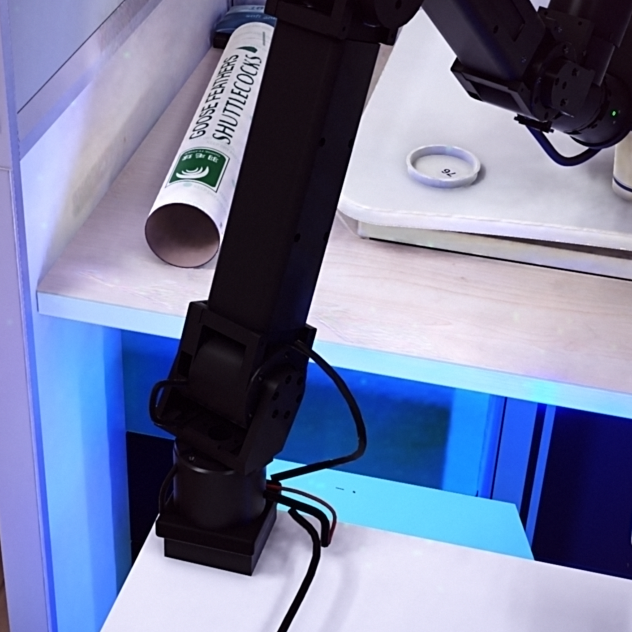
The white round lid at column 455, row 174 lies at roughly 4 feet from the camera.
The spot at pixel column 448, row 151 lies at roughly 4 feet from the camera.
The spot at pixel column 377, row 188 lies at roughly 4 feet from the camera.
